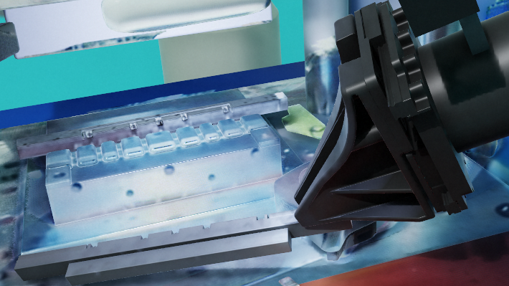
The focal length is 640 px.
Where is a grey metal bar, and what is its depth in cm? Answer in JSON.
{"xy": [100, 265], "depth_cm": 40.1}
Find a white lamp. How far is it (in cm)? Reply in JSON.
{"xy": [121, 11], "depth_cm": 29.7}
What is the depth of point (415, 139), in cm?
31.7
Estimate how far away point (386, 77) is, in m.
0.285
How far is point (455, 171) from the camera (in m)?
0.305
